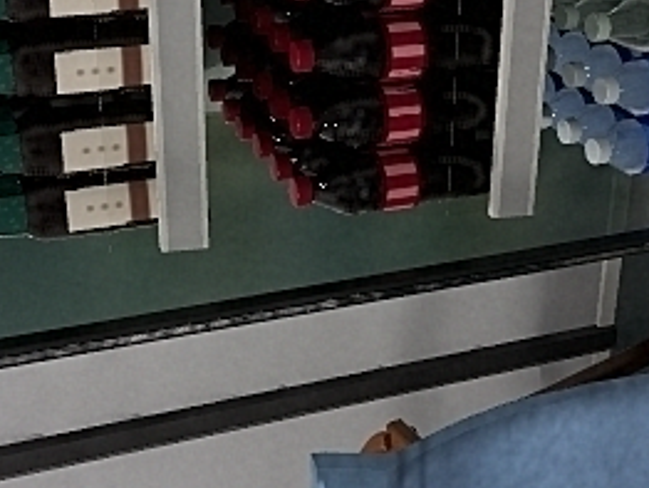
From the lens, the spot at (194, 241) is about 1.07 m away.
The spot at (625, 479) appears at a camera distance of 0.21 m.
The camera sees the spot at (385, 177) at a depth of 1.10 m.
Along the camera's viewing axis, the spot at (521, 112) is 1.10 m out.
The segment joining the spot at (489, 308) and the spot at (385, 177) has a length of 1.04 m.
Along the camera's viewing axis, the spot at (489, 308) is 2.09 m out.
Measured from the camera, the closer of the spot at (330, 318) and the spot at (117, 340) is the spot at (117, 340).
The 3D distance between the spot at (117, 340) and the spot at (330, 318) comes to 1.01 m.
